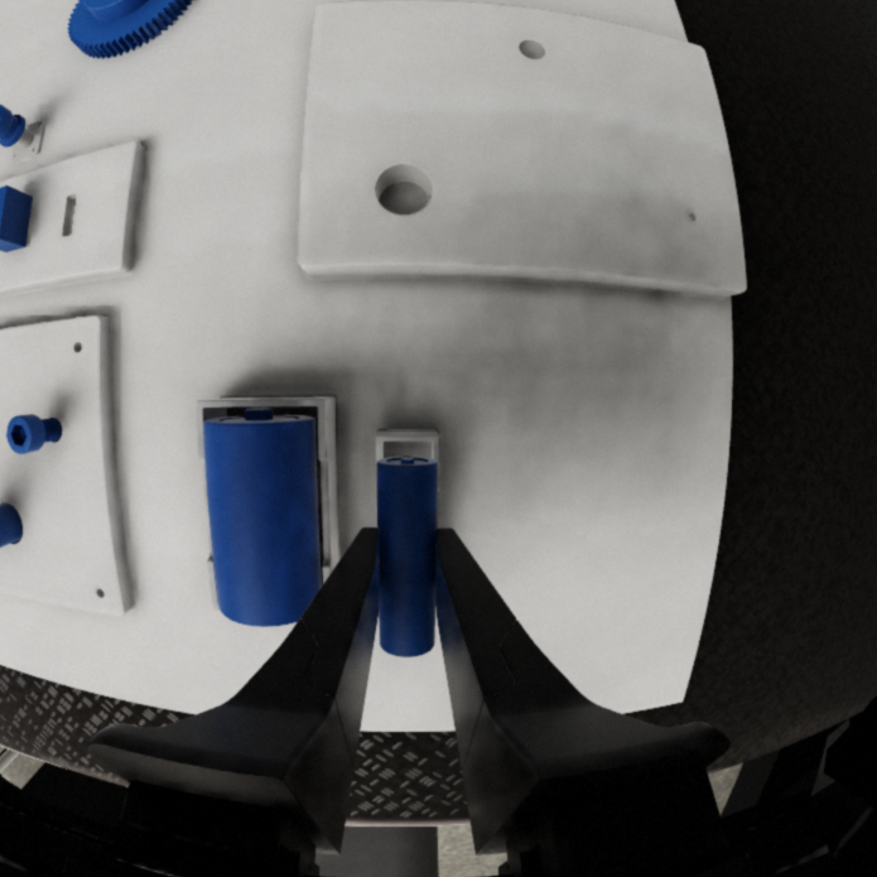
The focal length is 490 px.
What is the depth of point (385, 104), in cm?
12.9
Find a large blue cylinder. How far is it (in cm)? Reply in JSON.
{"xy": [254, 578], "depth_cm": 12.5}
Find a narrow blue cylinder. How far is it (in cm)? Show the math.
Location: (405, 573)
Endpoints: (380, 557), (435, 557)
Apparent span = 435 - 380 = 55 px
Physical span ≈ 1.3 cm
Distance = focal length × physical span / apparent span = 490 × 1.3 / 55 = 11.6 cm
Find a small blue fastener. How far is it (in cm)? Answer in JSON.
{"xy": [35, 432], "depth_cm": 12.9}
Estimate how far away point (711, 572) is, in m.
0.159
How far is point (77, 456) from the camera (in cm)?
14.7
